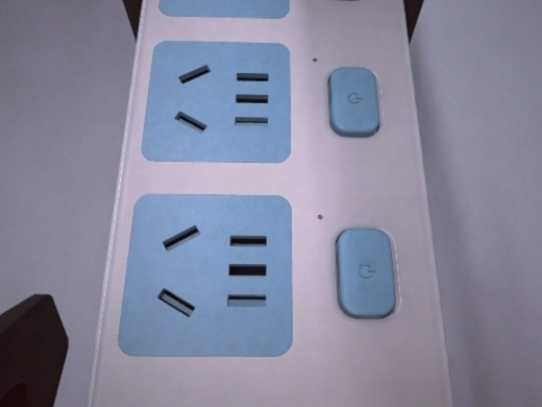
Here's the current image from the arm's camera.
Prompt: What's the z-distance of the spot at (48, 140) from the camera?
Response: Around 270 mm.

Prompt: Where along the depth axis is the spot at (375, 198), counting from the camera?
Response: Its depth is about 105 mm.

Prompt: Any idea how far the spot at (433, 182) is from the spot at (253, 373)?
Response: approx 196 mm

